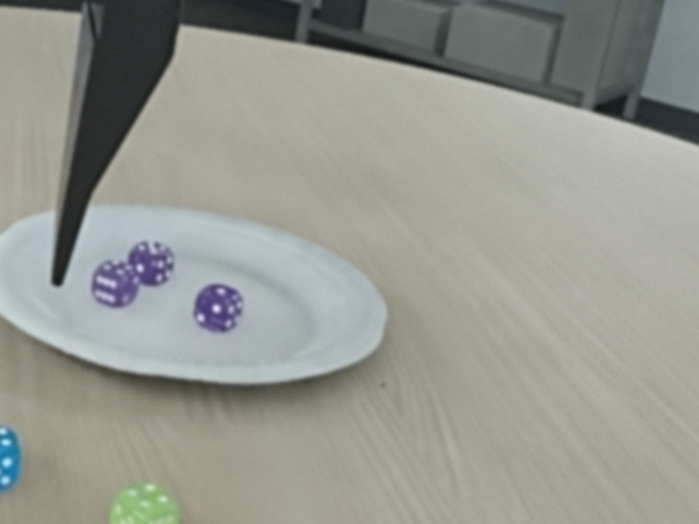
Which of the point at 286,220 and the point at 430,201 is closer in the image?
the point at 286,220

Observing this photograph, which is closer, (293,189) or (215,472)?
(215,472)

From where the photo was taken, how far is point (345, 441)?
428mm

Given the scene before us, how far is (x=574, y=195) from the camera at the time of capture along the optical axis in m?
0.732

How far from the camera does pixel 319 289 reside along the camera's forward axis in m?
0.522

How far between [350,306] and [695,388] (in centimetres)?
13.6

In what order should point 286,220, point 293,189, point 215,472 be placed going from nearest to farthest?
point 215,472 < point 286,220 < point 293,189

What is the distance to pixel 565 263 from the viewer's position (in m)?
0.626

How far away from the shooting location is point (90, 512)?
36.1 centimetres

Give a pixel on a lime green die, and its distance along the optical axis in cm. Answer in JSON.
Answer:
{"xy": [139, 518], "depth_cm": 34.2}

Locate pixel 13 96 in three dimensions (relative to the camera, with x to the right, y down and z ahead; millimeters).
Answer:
(-194, -96, 723)

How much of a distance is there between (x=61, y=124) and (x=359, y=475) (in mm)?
352

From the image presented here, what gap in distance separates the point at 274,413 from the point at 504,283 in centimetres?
18.3

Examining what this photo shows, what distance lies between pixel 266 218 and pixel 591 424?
199 mm

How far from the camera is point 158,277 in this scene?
1.661ft

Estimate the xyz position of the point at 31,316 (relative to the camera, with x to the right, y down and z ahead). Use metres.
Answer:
(-0.109, 0.019, 0.436)

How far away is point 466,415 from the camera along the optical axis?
462 mm

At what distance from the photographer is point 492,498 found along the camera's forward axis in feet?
1.356
